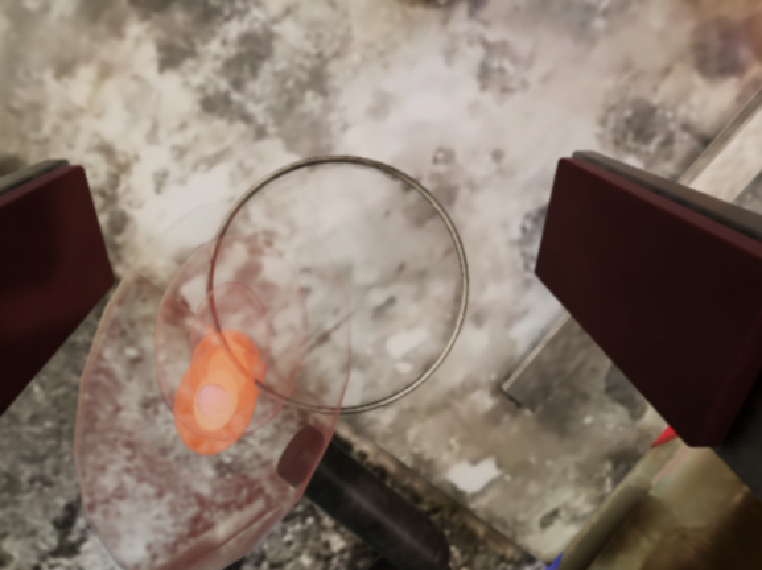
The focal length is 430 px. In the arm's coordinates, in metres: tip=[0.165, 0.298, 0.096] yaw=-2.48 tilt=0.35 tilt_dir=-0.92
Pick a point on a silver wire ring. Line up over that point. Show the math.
Silver wire ring: at (461, 310)
Where the gripper would land: (326, 219)
Gap right in the picture ≈ 0.032 m
Gap up in the picture ≈ -0.022 m
Picture right, in the arm's axes = (cos(yaw), sin(yaw)) = (cos(-2.48), sin(-2.48)) = (-0.789, -0.614)
Picture up, in the arm's axes = (-sin(yaw), cos(yaw)) = (0.614, -0.789)
Move = gap right × picture right + gap up × picture up = 0.032 × (-0.789, -0.614) + (-0.022) × (0.614, -0.789) = (-0.039, -0.002) m
New position = tip + move = (0.165, 0.298) + (-0.039, -0.002) = (0.126, 0.296) m
Distance to move = √((-0.039)² + (-0.002)²) = 0.039 m
Lined up to begin with (within 0.02 m)? 0.039 ≥ 0.02, so no
